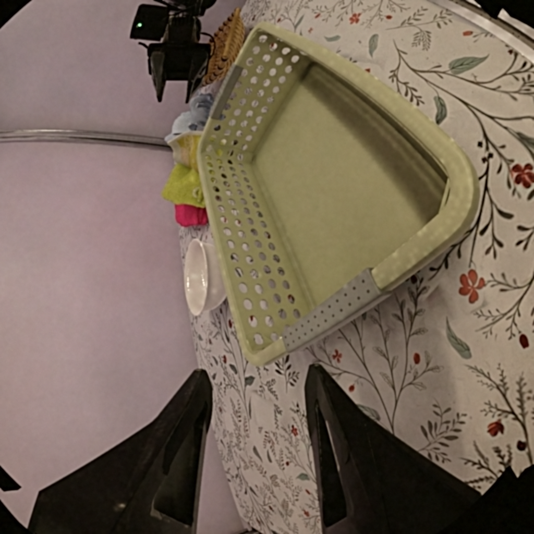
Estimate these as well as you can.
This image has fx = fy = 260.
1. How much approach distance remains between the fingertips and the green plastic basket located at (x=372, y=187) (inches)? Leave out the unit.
5.0
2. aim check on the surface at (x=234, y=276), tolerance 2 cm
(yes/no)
no
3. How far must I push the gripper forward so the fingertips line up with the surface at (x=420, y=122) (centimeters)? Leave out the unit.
2.8
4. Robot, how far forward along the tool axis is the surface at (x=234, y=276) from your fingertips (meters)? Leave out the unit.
0.137
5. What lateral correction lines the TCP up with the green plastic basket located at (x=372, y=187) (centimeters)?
right 9.4
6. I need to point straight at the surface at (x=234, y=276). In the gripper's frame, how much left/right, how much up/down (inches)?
left 0.7, then down 1.2
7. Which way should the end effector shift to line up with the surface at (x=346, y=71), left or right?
right
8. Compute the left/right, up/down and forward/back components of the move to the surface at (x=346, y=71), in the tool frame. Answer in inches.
right 2.0, then up 5.0, then forward 3.0
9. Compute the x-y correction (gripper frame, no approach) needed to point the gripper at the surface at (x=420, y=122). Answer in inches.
right 2.6, then up 3.9
